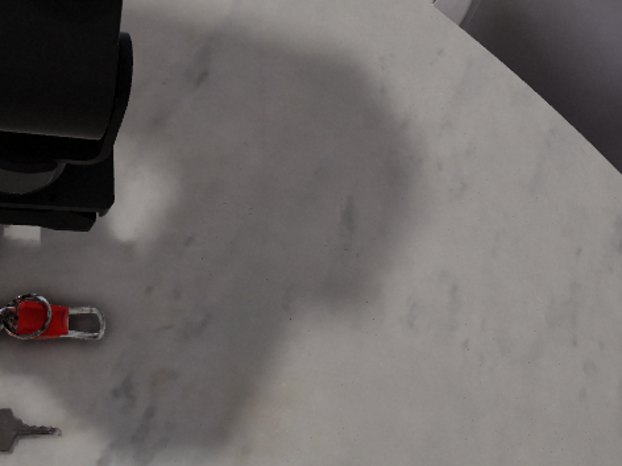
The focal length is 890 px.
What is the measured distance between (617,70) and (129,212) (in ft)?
3.270

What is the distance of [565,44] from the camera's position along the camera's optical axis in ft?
4.607

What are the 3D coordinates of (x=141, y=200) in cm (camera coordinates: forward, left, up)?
(59.6, 11.2, 2.2)

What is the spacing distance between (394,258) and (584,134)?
35.71 inches

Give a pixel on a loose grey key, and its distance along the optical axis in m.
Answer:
(0,425), 0.513 m

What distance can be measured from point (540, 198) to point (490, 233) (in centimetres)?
6.7

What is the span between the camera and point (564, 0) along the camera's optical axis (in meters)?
1.367

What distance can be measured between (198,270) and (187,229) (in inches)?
1.14

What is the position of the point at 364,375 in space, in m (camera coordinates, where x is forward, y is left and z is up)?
(0.623, -0.037, -0.100)

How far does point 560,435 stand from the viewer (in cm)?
67.7

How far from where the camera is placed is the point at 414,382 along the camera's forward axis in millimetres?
638

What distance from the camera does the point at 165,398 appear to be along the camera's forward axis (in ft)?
1.839

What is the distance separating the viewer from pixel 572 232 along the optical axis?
748mm

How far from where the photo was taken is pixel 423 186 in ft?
2.289

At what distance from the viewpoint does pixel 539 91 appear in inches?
58.61
